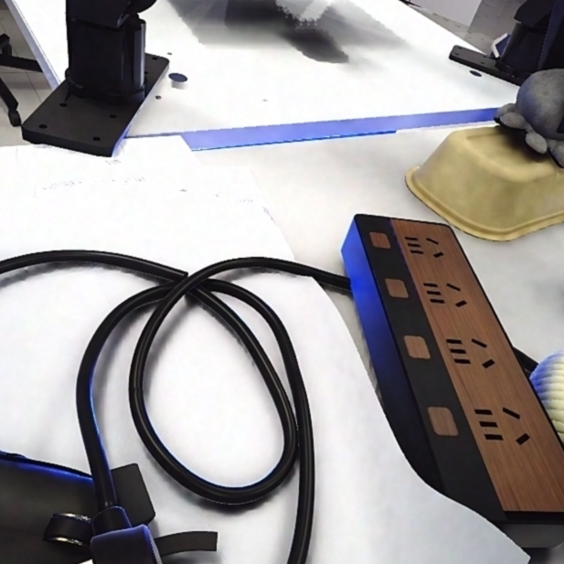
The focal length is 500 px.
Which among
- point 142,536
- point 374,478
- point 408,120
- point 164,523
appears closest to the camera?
point 142,536

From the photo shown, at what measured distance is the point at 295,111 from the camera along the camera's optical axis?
515 mm

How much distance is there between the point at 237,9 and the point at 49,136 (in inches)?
17.21

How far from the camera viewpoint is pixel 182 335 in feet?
0.866

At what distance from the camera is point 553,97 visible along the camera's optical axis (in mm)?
409

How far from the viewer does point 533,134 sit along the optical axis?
415mm

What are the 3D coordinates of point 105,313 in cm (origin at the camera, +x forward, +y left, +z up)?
(26.3, 9.5, -1.7)

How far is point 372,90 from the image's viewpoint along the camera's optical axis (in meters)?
0.603

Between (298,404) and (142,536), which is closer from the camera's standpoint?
(142,536)

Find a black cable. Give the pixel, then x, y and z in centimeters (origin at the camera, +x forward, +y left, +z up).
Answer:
(186, 284), at (27.1, 5.2, -0.2)

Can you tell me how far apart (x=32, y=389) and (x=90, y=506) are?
7.8 cm

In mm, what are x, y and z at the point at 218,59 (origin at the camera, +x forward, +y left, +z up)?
(558, 72, 248)

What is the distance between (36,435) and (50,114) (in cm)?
27.4

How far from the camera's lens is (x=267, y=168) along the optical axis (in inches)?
16.43

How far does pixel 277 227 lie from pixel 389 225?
0.080 meters

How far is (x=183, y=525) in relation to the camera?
0.194 m

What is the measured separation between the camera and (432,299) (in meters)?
0.281

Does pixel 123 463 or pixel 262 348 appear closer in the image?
pixel 123 463
